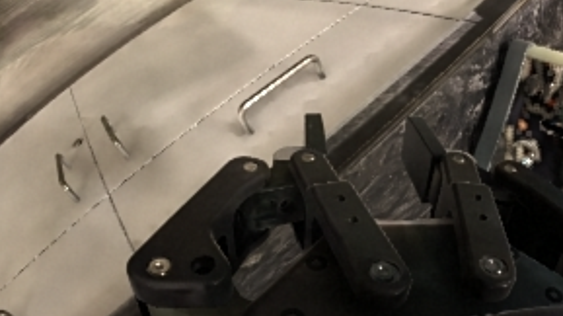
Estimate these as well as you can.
Prompt: How far should the end effector advance along its axis to be level with the cabinet door @ <248, 41>? Answer in cm.
Response: 40.6 centimeters

Prompt: Tell me the up/down offset of pixel <400, 199> relative to the end effector's line of sight in the wrist image. Answer in cm.
Response: down: 11.7 centimeters

Prompt: How far do I need to slide sideways to line up with the cabinet door @ <248, 41>? Answer in cm.
Response: left: 9.7 centimeters

